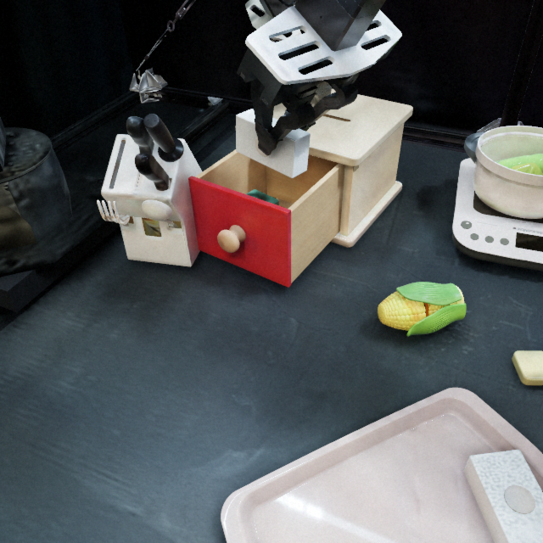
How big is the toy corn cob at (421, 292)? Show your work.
Actual size ~ 5.9 cm
Edges: (397, 291), (461, 295)
Apparent size = sqrt((461 - 397)**2 + (295 - 291)**2) = 64 px
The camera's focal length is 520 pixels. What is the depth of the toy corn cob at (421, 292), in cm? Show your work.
Depth = focal length * actual size / apparent size = 520 * 5.9 / 64 = 47.9 cm
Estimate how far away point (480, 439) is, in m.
0.40
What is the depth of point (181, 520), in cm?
35.7
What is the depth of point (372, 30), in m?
0.41
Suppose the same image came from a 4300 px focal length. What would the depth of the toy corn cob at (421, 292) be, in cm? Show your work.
Depth = focal length * actual size / apparent size = 4300 * 5.9 / 64 = 396.4 cm
